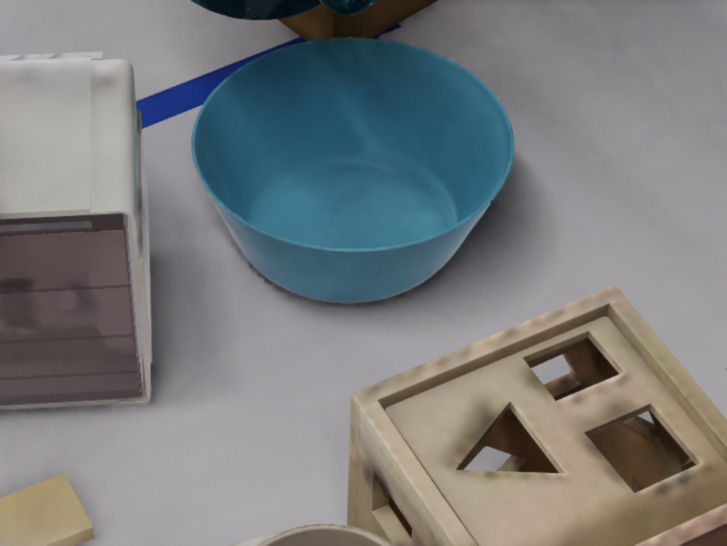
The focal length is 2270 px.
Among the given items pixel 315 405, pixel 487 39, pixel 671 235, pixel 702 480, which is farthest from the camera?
pixel 487 39

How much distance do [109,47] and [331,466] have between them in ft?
1.180

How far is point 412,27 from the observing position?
1413 mm

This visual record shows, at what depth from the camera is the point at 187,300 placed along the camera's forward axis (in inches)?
49.07

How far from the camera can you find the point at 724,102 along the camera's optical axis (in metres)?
1.368

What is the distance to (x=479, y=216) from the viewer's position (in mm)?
1214

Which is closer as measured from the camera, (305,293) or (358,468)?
(358,468)

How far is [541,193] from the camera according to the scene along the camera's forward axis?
4.298ft

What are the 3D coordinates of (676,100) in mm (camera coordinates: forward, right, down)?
(1369, 189, -104)

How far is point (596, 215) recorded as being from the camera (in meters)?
1.298

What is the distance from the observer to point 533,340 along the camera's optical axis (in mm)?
1041

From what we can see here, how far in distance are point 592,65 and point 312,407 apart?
0.325 meters

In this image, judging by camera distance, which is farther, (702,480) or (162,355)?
(162,355)

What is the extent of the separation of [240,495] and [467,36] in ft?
1.268

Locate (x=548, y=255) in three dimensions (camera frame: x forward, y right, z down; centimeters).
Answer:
(127.5, 10.4, -1.0)

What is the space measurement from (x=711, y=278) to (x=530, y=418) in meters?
0.288

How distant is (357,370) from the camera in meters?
1.212

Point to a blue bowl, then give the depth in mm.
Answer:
(361, 123), 1318 mm
